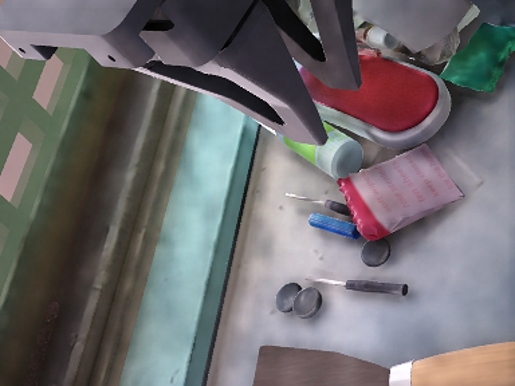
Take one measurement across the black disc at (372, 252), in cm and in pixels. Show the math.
True span ≈ 2.1 cm
Opposite edges: (360, 255), (391, 250)
Span in pixels = sqrt((391 - 360)^2 + (255 - 250)^2) = 31 px
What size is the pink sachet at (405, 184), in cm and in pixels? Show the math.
True span ≈ 6.8 cm
Opposite edges: (350, 213), (443, 166)
Span in pixels = sqrt((443 - 350)^2 + (213 - 166)^2) = 104 px
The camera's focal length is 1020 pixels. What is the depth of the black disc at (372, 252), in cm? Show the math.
Distance = focal length * true span / span in pixels = 1020 * 2.1 / 31 = 69.1 cm
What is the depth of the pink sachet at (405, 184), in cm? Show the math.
Distance = focal length * true span / span in pixels = 1020 * 6.8 / 104 = 66.7 cm
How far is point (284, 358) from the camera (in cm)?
64.5
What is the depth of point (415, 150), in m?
0.69
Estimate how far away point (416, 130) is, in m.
0.68
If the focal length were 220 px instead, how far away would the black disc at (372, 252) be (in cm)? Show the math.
Distance = focal length * true span / span in pixels = 220 * 2.1 / 31 = 14.9 cm
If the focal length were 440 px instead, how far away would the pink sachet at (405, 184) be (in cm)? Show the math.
Distance = focal length * true span / span in pixels = 440 * 6.8 / 104 = 28.8 cm
